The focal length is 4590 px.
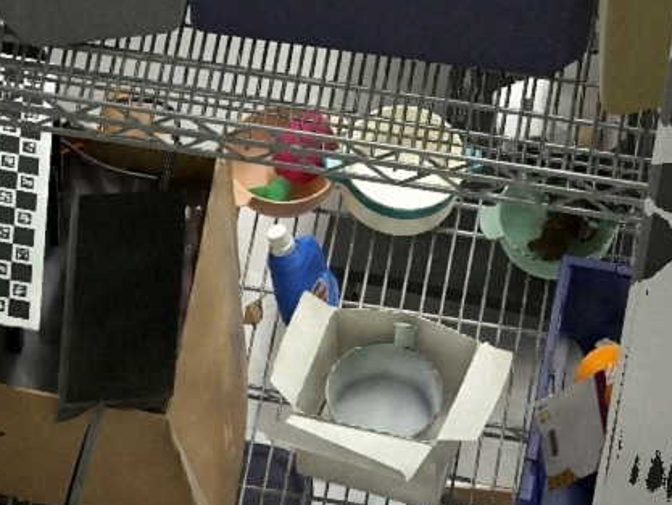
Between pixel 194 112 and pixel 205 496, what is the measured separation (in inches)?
50.33

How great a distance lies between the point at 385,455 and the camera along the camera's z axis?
13.966 feet

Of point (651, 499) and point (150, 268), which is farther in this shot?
point (150, 268)

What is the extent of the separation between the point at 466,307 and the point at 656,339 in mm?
2669

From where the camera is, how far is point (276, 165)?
368.6 centimetres

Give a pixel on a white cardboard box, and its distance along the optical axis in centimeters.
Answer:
(331, 334), 441.4 centimeters

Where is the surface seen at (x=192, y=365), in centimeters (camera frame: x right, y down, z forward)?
(-13.4, 10.6, 430.4)

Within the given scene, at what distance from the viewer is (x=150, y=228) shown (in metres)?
4.268

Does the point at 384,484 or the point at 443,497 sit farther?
the point at 443,497

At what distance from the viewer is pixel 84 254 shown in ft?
13.932

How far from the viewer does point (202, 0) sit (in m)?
3.657

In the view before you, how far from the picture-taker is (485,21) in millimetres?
3626

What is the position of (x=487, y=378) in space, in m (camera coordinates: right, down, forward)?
(0.143, 0.119, 4.349)

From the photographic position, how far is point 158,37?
5.612 meters

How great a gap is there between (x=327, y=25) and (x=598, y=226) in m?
0.923

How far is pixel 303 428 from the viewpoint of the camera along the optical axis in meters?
4.296

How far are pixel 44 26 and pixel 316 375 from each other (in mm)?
834
